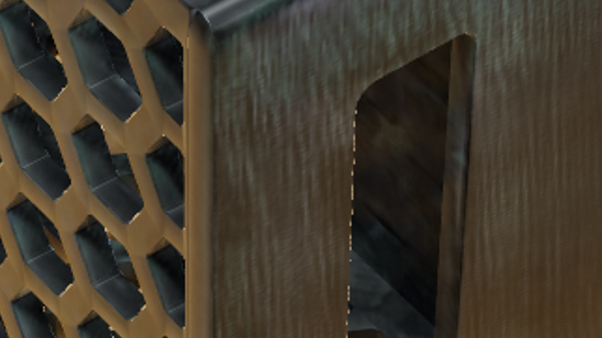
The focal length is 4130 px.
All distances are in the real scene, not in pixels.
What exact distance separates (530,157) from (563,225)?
1.8 centimetres

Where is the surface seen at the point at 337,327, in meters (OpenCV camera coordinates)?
(0.005, 0.020, 0.515)

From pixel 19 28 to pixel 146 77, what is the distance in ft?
0.112

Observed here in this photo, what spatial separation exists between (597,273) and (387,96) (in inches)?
1.91

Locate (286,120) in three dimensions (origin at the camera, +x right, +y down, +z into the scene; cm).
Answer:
(-0.2, -0.6, 48.0)

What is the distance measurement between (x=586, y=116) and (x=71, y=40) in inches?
2.78

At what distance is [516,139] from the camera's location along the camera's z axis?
515 mm

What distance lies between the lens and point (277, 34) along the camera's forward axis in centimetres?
46.9

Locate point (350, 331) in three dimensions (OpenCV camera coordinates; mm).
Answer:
(7, 24, 600)

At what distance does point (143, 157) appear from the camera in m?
0.490

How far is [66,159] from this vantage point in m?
0.509

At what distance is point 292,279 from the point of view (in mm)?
501

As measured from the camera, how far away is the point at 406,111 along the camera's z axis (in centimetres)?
57.8

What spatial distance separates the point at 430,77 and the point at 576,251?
0.040 m

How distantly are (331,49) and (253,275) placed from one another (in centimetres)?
3.3

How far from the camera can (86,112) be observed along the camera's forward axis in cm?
49.8

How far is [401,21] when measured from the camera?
483 mm

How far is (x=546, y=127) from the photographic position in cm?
51.8
